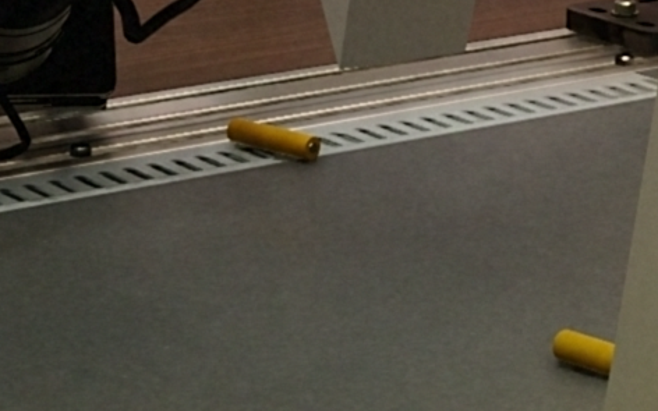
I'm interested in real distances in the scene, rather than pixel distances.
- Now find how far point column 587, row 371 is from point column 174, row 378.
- 13.4 centimeters or so.
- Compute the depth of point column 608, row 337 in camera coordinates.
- The camera is 105.1 centimeters from point column 608, row 337.
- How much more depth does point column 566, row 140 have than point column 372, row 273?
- My estimate is 17.8 centimeters.
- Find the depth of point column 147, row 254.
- Roughly 113.9 centimeters.
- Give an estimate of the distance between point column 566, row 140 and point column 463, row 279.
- Just about 19.8 centimeters.
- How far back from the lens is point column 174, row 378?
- Around 101.0 centimeters.
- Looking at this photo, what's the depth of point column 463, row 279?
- About 111.2 centimeters.
